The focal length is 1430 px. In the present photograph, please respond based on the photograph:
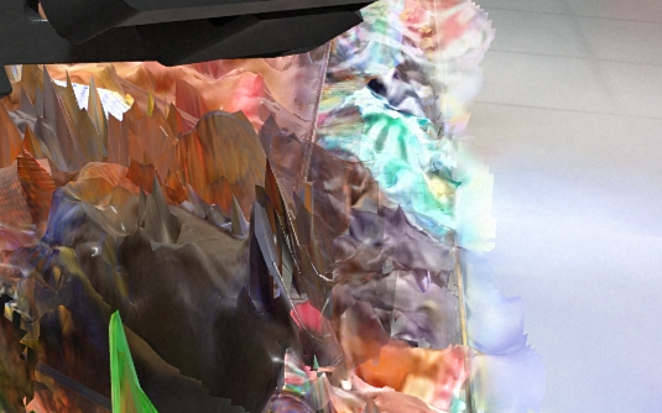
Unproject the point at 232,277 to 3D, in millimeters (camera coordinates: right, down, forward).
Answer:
(-37, 27, 535)

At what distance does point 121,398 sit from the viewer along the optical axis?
1.387ft

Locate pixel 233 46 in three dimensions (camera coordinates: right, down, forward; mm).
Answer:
(-19, -30, 270)

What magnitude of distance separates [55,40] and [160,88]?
0.577 metres

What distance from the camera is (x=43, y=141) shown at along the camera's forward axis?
0.568 m

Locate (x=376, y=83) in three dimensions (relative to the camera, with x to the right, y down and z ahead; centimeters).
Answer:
(5.7, -15.3, 177.6)

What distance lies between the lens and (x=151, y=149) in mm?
602

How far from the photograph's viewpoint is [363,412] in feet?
3.155

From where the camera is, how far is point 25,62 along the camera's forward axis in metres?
0.325

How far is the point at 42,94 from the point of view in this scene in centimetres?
58.4

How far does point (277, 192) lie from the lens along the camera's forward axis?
0.544 m

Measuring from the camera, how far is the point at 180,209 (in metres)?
0.552

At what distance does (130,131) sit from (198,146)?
3.0 centimetres

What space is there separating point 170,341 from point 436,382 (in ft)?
2.223

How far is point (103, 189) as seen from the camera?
559 millimetres

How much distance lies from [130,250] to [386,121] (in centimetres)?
109.5

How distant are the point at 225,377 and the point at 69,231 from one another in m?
0.081
